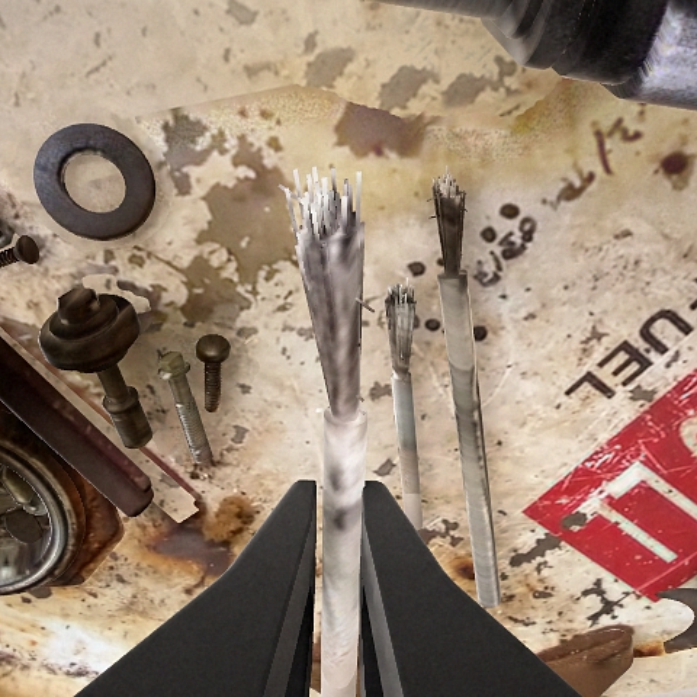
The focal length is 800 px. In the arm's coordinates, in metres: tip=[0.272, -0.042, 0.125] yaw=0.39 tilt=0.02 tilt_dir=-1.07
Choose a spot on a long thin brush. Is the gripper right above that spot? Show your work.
Long thin brush: pixel (452, 243)
Where the gripper would land: (343, 249)
Offset right in the image: about 0.027 m
Offset up in the image: about 0.005 m
Image right, in the arm's axes = (cos(yaw), sin(yaw)) = (cos(0.39), sin(0.39)) = (0.925, 0.380)
Image up, in the arm's axes = (-sin(yaw), cos(yaw)) = (-0.380, 0.925)
Move = offset right * image right + offset up * image up = 0.027 * (0.925, 0.380) + 0.005 * (-0.380, 0.925) = (0.023, 0.015) m
Goal = tip + move = (0.272, -0.042) + (0.023, 0.015) = (0.295, -0.027) m
Distance to move = sqrt(0.023^2 + 0.015^2) = 0.027 m
Lined up (within 0.02 m)? 0.027 >= 0.02, so no
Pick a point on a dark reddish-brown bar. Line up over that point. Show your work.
Dark reddish-brown bar: pixel (102, 468)
Where the gripper would land: (343, 249)
Offset right in the image: about -0.068 m
Offset up in the image: about -0.064 m
Image right, in the arm's axes = (cos(yaw), sin(yaw)) = (cos(0.39), sin(0.39)) = (0.925, 0.380)
Image up, in the arm's axes = (-sin(yaw), cos(yaw)) = (-0.380, 0.925)
Move = offset right * image right + offset up * image up = -0.068 * (0.925, 0.380) + (-0.064) * (-0.380, 0.925) = (-0.039, -0.085) m
Goal = tip + move = (0.272, -0.042) + (-0.039, -0.085) = (0.233, -0.127) m
Distance to move = sqrt((-0.039)^2 + (-0.085)^2) = 0.094 m
Lined up already (within 0.02 m)? 0.094 >= 0.02, so no
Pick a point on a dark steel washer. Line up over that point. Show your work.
Dark steel washer: pixel (129, 153)
Where the gripper would land: (343, 249)
Offset right in the image: about -0.051 m
Offset up in the image: about 0.025 m
Image right, in the arm's axes = (cos(yaw), sin(yaw)) = (cos(0.39), sin(0.39)) = (0.925, 0.380)
Image up, in the arm's axes = (-sin(yaw), cos(yaw)) = (-0.380, 0.925)
Move = offset right * image right + offset up * image up = -0.051 * (0.925, 0.380) + 0.025 * (-0.380, 0.925) = (-0.057, 0.004) m
Goal = tip + move = (0.272, -0.042) + (-0.057, 0.004) = (0.215, -0.038) m
Distance to move = sqrt((-0.057)^2 + 0.004^2) = 0.057 m
Lined up already (within 0.02 m)? 0.057 >= 0.02, so no
